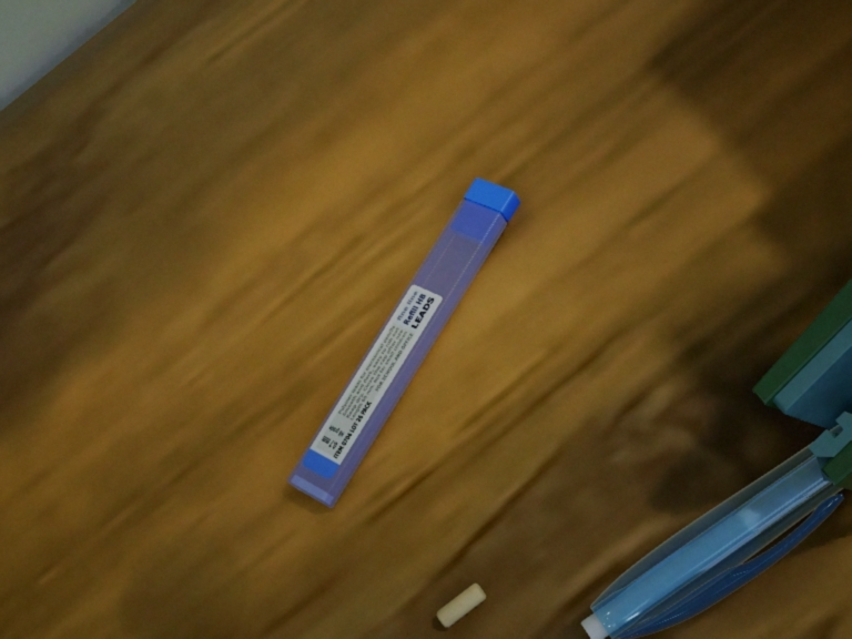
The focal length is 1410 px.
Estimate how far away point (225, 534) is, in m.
0.294
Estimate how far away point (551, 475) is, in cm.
27.1
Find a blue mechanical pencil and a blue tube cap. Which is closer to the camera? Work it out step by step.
Blue mechanical pencil: pixel (673, 587), depth: about 23.2 cm
Blue tube cap: pixel (487, 192), depth: about 29.9 cm
Compare the depths: 23.2 < 29.9
Closer: blue mechanical pencil
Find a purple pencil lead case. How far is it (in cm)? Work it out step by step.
Position in the image: (325, 472)
Opposite edges: (308, 495), (487, 208)
Size in the image = sqrt((487 - 308)^2 + (495 - 208)^2) = 338 px
True size: about 7.1 cm
Distance from the camera = focal length * true size / size in the image = 1410 * 7.1 / 338 = 29.6 cm
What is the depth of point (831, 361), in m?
0.220
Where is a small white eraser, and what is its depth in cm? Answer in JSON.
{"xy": [475, 596], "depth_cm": 26.3}
